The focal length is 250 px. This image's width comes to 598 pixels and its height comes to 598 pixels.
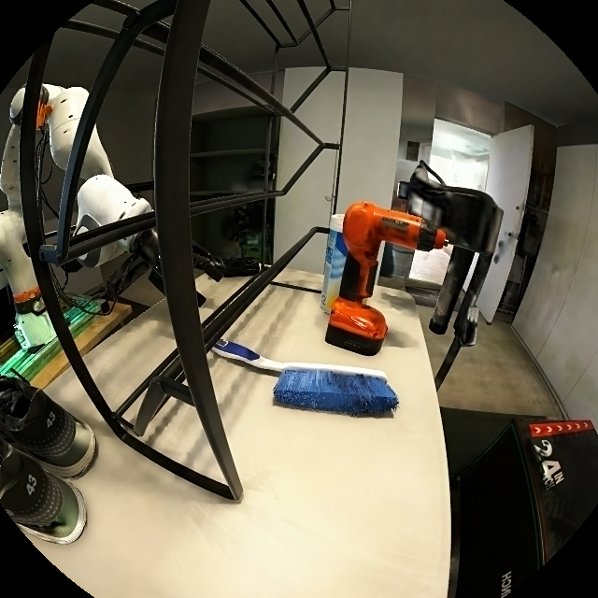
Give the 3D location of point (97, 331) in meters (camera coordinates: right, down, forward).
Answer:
(-0.641, 0.103, 0.609)

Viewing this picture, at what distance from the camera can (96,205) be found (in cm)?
31.6

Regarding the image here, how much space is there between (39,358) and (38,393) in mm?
514

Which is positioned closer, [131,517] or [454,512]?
[131,517]

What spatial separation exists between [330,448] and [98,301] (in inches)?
35.03

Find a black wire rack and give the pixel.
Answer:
[194,360]

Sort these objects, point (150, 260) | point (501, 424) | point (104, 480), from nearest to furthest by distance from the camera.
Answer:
point (104, 480)
point (150, 260)
point (501, 424)

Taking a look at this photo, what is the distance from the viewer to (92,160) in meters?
0.33

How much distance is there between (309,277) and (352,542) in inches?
25.53

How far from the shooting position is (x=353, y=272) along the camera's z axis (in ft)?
1.33

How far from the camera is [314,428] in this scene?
293 mm

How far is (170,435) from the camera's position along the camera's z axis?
25.2 cm

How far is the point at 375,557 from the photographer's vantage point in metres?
0.14

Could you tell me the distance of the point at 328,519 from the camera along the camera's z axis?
18.4 centimetres

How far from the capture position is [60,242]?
106mm

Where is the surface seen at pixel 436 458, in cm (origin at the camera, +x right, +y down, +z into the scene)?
(18.0, 20.8, 24.4)

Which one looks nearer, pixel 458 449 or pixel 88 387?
pixel 88 387

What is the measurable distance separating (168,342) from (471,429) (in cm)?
161.7
